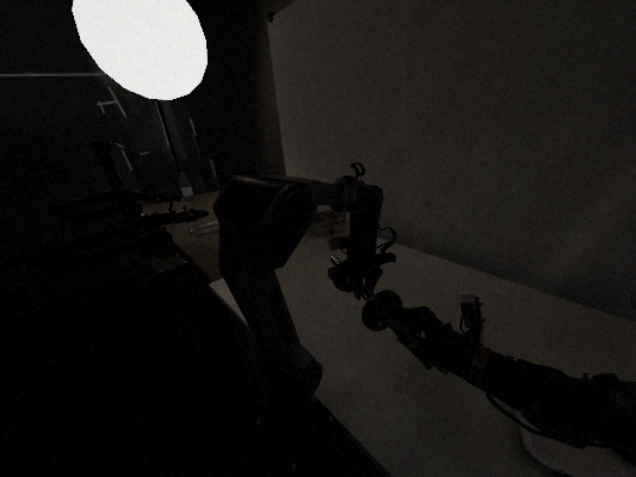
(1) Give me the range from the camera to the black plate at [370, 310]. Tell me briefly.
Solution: The black plate at [370, 310] sits about 476 mm away.
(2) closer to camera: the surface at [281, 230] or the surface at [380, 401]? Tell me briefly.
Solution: The closer one is the surface at [281, 230].
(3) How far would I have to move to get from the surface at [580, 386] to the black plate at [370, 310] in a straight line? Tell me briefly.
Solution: I'd say 294 mm.
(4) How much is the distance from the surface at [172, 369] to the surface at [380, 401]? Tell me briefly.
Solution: Just about 1147 mm.
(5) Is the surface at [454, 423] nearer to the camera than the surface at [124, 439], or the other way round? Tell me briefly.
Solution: The surface at [454, 423], by the look of it.
